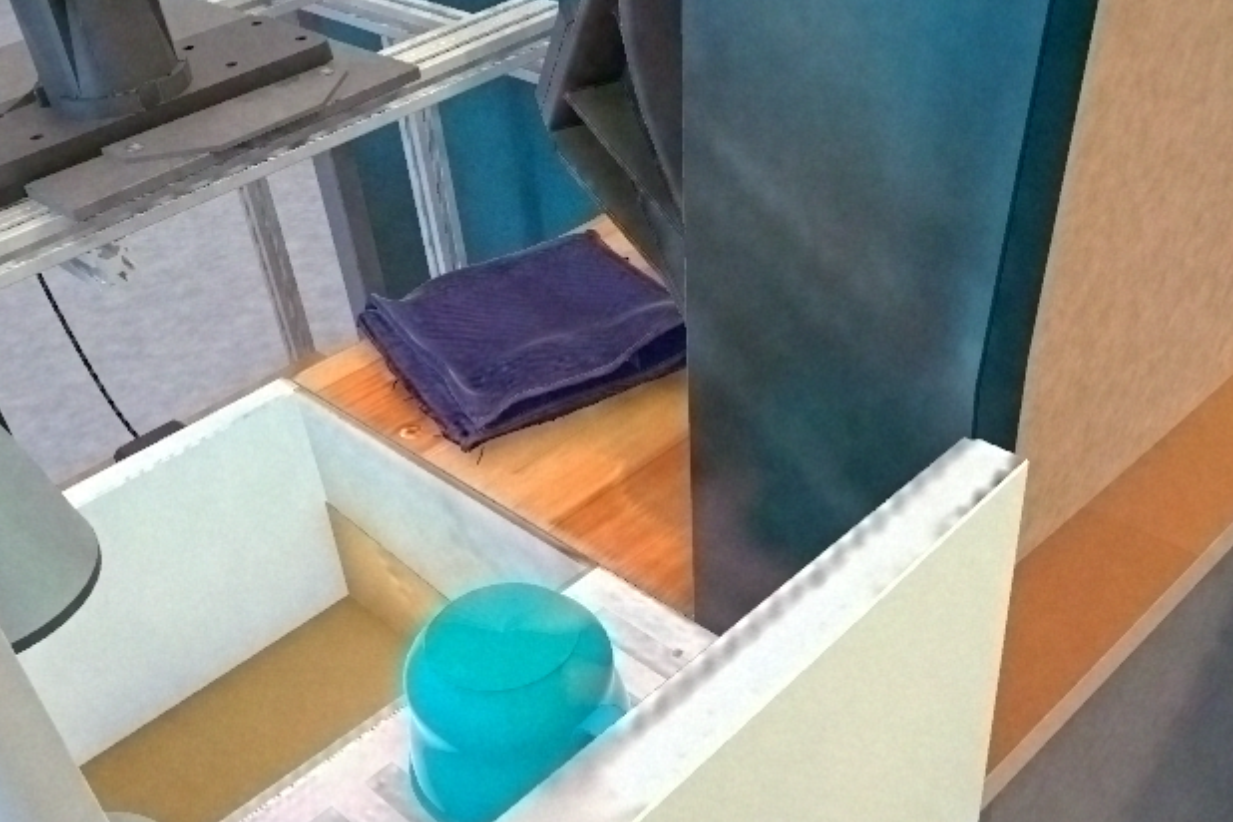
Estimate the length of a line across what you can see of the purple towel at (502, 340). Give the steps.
Physical size ≈ 10.5 cm
Opposite edges: (393, 383), (657, 282)
Apparent size = √((657 - 393)² + (383 - 282)²) = 283 px
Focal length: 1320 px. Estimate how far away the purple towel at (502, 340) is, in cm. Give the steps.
Depth = focal length · physical size / apparent size = 1320 · 10.5 / 283 = 49.0 cm
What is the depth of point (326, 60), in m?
0.648
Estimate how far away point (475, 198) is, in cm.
102.8
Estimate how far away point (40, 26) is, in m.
0.568
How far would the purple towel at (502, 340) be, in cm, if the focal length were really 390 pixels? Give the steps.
Depth = focal length · physical size / apparent size = 390 · 10.5 / 283 = 14.5 cm
